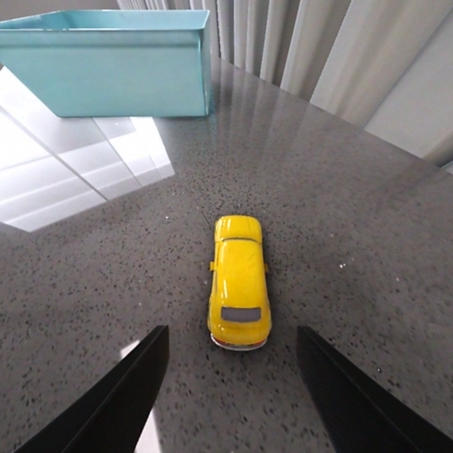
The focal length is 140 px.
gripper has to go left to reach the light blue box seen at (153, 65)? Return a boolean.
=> true
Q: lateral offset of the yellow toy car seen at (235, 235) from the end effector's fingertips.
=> 0.4 cm right
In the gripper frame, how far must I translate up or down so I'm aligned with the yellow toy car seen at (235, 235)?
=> 5.1 cm up
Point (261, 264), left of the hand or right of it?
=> right
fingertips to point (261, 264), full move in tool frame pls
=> 2.1 cm right, 3.5 cm up, 2.3 cm forward
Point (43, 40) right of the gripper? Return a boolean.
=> false
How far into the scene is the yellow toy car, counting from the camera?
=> 11.7 cm
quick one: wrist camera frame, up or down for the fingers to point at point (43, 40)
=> up
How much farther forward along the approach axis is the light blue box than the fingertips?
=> 15.7 cm
